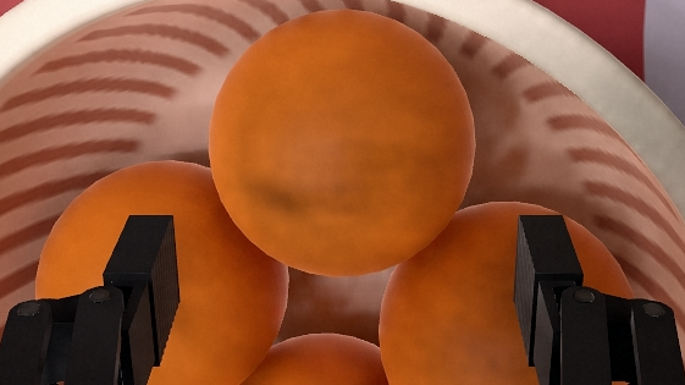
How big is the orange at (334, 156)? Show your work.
True span ≈ 5.8 cm
Edges: (282, 262), (402, 23)
Apparent span = √((402 − 282)² + (262 − 23)²) = 267 px
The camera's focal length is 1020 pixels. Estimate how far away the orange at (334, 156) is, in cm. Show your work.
Distance = focal length × true span / apparent span = 1020 × 5.8 / 267 = 22.2 cm
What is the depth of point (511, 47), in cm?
17.7
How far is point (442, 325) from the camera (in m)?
0.22
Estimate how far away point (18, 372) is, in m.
0.14
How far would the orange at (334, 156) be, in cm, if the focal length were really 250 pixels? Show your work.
Distance = focal length × true span / apparent span = 250 × 5.8 / 267 = 5.4 cm
